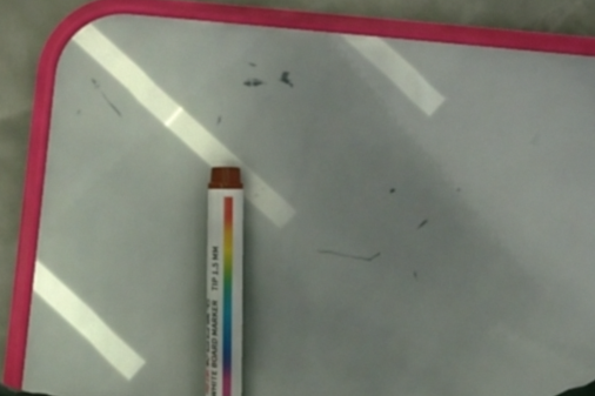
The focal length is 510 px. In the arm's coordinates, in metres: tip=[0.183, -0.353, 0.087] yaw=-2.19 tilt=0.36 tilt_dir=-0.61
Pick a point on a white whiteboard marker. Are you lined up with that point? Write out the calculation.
White whiteboard marker: pixel (225, 309)
Going straight down, the gripper lands at: (249, 325)
Error right in the picture ≈ -0.007 m
Error up in the picture ≈ 0.007 m
Picture right, in the arm's axes = (cos(yaw), sin(yaw)) = (cos(-2.19), sin(-2.19)) = (-0.580, -0.814)
Picture up, in the arm's axes = (-sin(yaw), cos(yaw)) = (0.814, -0.580)
Move = error right × picture right + error up × picture up = -0.007 × (-0.580, -0.814) + 0.007 × (0.814, -0.580) = (0.010, 0.002) m
New position = tip + move = (0.183, -0.353) + (0.010, 0.002) = (0.193, -0.351) m
Distance to move = √(0.010² + 0.002²) = 0.010 m
Lined up (within 0.02 m)? 0.010 < 0.02, so yes
